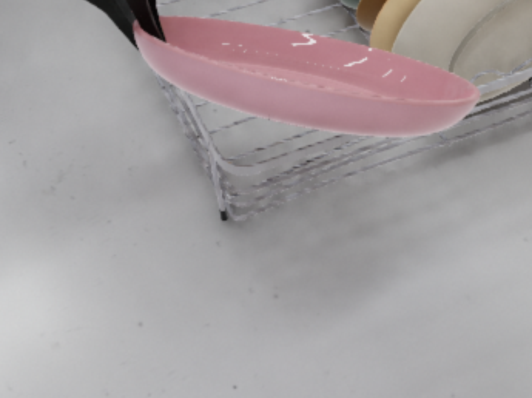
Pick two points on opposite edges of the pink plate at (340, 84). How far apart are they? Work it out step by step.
Real span ≈ 17.3 cm
Opposite edges: (137, 46), (468, 112)
Apparent span = sqrt((468 - 137)^2 + (112 - 46)^2) = 338 px
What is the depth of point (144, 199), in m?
0.753
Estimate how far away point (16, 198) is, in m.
0.749
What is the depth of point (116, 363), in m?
0.664
